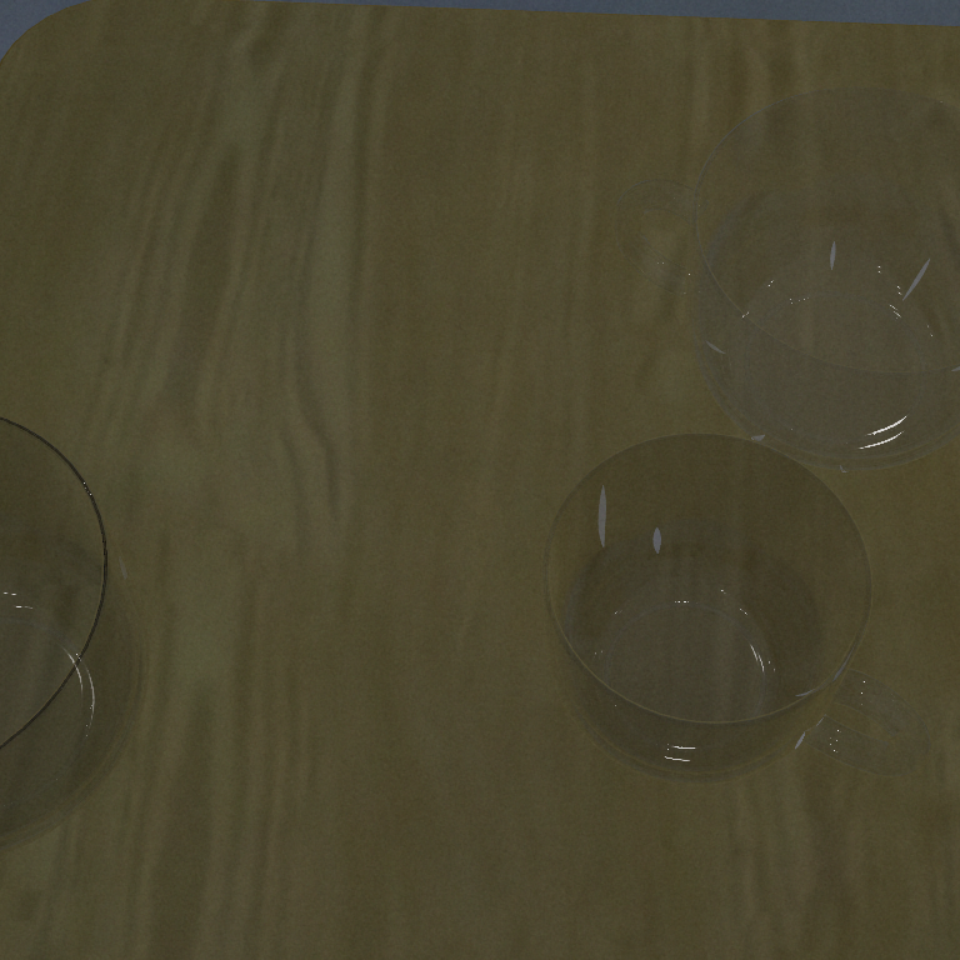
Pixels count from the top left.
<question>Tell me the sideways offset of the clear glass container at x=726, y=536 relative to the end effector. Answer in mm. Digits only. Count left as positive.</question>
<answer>-56</answer>
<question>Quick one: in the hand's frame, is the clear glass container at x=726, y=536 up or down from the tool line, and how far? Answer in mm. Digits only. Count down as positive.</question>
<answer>127</answer>
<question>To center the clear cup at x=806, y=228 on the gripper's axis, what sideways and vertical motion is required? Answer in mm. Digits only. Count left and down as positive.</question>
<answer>[-89, 70]</answer>
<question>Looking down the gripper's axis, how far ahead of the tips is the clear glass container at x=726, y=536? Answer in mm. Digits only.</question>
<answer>281</answer>
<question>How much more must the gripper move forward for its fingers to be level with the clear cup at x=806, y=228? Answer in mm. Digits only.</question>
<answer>377</answer>
